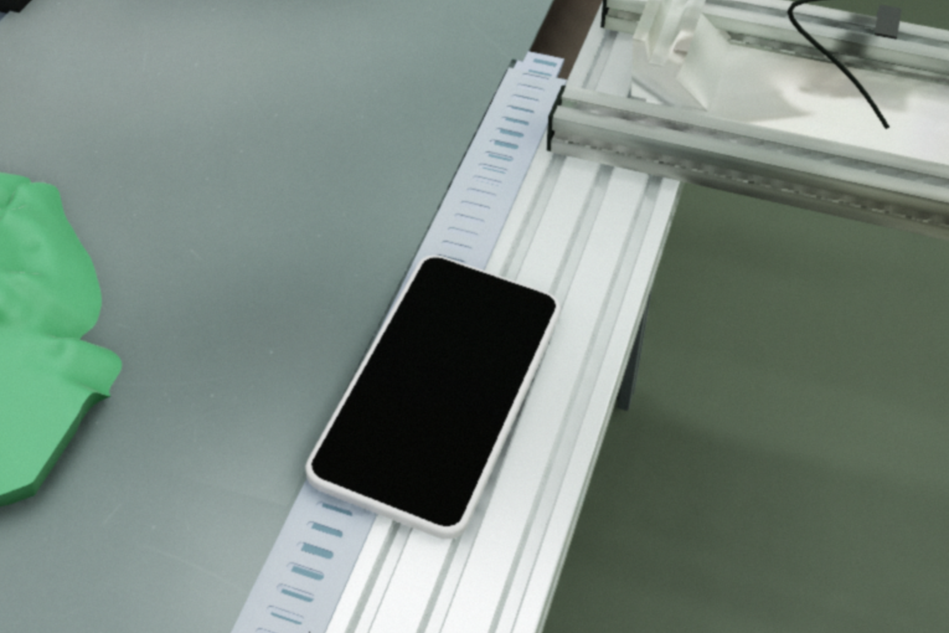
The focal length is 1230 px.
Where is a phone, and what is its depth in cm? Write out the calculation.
Pixel: (428, 385)
Endpoints: (363, 360), (510, 425)
Span in the image = sqrt((510 - 363)**2 + (425 - 360)**2) = 161 px
Physical span ~ 8.2 cm
Depth = focal length * physical span / span in the image = 1230 * 8.2 / 161 = 62.6 cm
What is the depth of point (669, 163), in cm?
73.0
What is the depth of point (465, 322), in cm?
65.0
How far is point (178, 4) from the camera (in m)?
0.860
